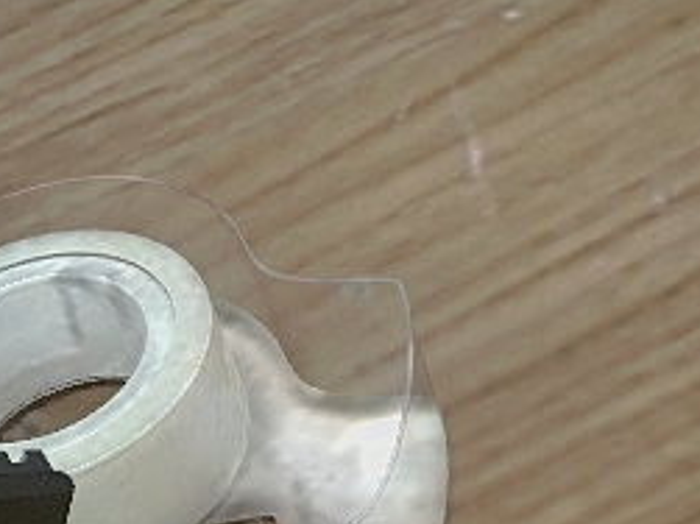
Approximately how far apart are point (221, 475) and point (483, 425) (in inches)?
1.26

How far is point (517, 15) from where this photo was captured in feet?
1.31

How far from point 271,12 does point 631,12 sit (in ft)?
0.18

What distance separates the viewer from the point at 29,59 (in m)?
0.42

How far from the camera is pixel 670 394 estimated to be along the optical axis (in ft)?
1.11

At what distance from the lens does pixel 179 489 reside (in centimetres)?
33.2

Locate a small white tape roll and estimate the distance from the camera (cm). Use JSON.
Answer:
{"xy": [193, 413], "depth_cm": 33.1}

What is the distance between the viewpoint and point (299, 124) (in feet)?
1.29

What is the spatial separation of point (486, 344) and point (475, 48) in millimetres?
60

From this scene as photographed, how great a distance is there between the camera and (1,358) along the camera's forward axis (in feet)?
1.17

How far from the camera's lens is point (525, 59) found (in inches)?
15.41

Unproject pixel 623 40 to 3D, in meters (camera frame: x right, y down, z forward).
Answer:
(0.037, -0.030, 0.389)

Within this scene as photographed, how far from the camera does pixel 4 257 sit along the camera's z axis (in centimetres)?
35.4

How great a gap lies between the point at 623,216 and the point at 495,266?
0.058 ft

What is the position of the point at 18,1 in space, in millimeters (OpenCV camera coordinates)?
(-50, -40, 432)
